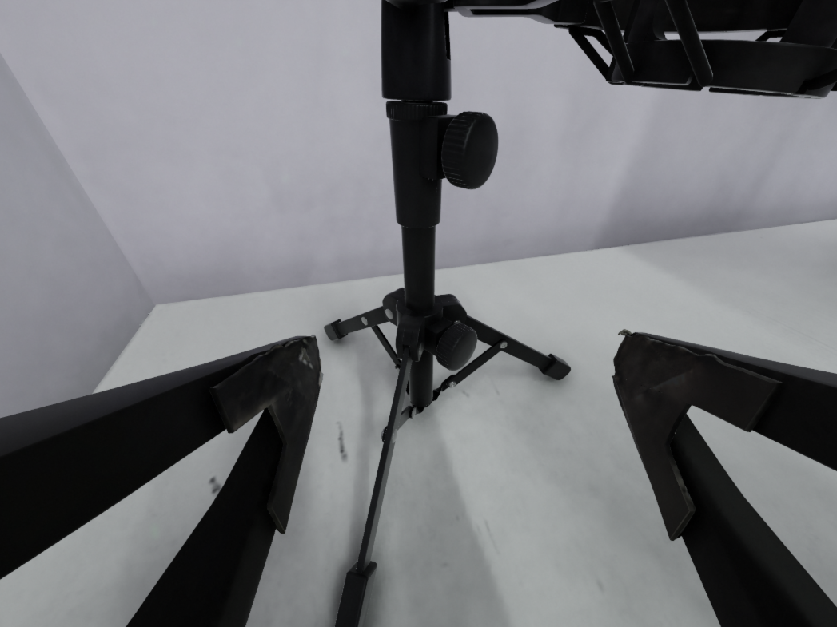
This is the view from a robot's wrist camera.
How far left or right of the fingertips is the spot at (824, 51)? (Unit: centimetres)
That's 7.0 centimetres to the right.
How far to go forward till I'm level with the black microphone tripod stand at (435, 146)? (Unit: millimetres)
47 millimetres in the pointing direction.
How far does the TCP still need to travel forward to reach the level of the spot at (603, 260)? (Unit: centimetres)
29.8 centimetres or so.
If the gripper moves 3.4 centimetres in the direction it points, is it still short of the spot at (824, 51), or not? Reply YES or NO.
NO
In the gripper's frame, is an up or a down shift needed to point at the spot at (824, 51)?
To aim directly at the spot at (824, 51), the end effector must shift, in its own frame, up.
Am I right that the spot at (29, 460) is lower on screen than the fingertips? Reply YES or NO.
YES.
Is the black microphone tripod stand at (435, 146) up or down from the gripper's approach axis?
It's up.
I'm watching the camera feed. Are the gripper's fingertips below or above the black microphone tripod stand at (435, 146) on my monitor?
In the photo, the gripper's fingertips are below the black microphone tripod stand at (435, 146).
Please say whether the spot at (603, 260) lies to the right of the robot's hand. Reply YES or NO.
YES
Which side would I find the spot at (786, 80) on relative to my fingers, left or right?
Confirmed: right.
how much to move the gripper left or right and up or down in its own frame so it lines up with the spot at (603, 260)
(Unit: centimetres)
Go 19.2 centimetres to the right and 7.4 centimetres down.
